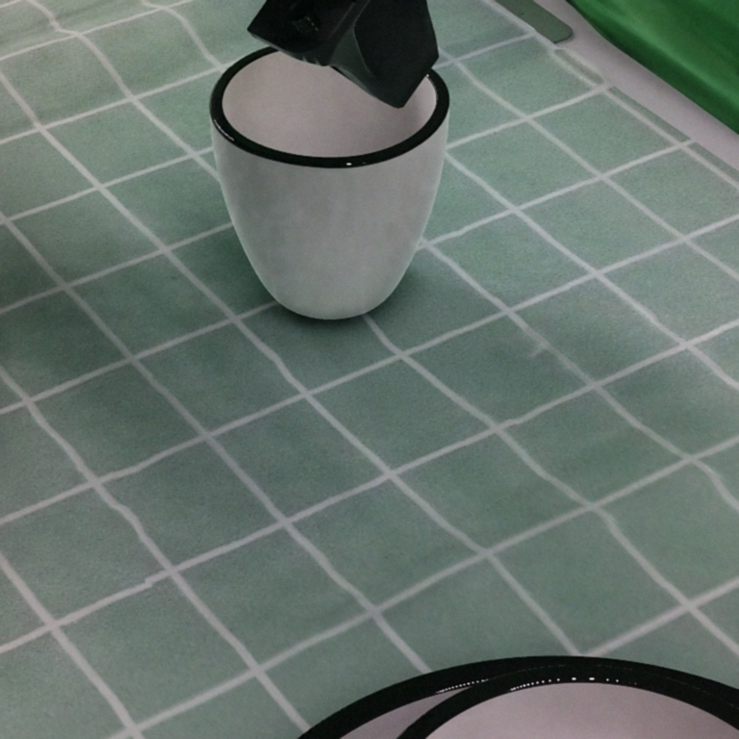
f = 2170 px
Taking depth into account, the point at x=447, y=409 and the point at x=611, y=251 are 0.104 m apart.
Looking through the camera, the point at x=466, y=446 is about 0.674 m away.
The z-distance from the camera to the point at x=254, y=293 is 0.736 m.
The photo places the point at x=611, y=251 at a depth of 0.755 m.
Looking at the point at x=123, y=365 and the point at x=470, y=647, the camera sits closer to the point at x=470, y=647.
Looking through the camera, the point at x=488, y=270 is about 0.746 m away.
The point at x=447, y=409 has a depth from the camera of 0.688 m.
